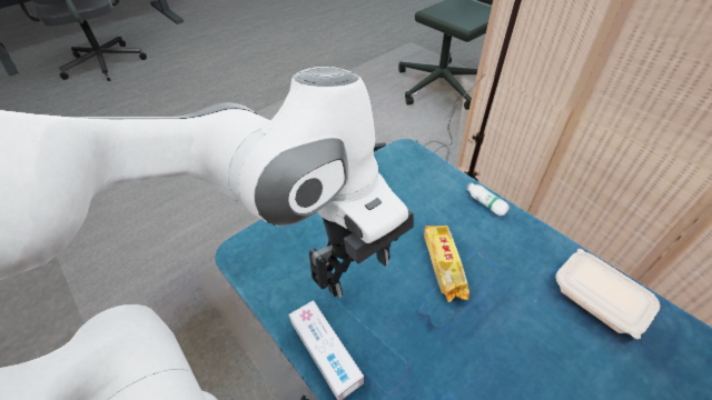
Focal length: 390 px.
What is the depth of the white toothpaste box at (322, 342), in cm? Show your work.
Physical size ≈ 19.7 cm
Edges: (301, 306), (352, 391)
Size in the image = √((352 - 301)² + (391 - 306)²) = 99 px
Distance = focal length × physical size / size in the image = 390 × 19.7 / 99 = 77.6 cm
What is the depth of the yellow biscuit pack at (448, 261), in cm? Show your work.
Physical size ≈ 6.4 cm
Edges: (433, 266), (460, 258)
Size in the image = √((460 - 433)² + (266 - 258)²) = 28 px
Distance = focal length × physical size / size in the image = 390 × 6.4 / 28 = 89.1 cm
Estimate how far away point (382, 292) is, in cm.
90.5
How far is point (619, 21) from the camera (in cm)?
115.7
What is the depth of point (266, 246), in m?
1.004
